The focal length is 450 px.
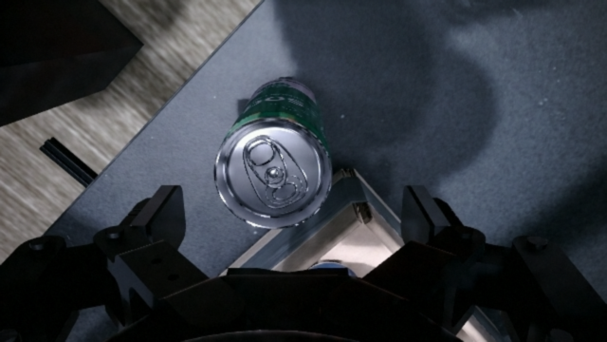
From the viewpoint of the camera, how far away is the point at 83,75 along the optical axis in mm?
797

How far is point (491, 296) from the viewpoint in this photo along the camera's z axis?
5.00 inches

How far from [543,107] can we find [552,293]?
0.258 metres

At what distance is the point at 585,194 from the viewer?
1.127ft

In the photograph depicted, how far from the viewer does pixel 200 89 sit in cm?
31.7

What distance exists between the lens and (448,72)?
314mm

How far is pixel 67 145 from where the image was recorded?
105.3cm

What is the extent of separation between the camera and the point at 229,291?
0.091 metres

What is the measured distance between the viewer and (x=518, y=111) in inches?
12.72

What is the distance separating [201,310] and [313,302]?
27 millimetres

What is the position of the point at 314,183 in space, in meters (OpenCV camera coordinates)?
(0.005, 0.006, 0.202)

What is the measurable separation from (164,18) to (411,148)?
79.9cm

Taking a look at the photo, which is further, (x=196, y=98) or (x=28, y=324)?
(x=196, y=98)

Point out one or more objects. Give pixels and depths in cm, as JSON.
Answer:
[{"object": "green can", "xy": [281, 117], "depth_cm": 18.9}]

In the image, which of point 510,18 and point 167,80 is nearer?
point 510,18

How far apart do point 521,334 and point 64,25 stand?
803mm

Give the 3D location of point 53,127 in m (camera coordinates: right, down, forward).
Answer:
(-0.576, -0.099, 1.039)

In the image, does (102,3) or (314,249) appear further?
(102,3)
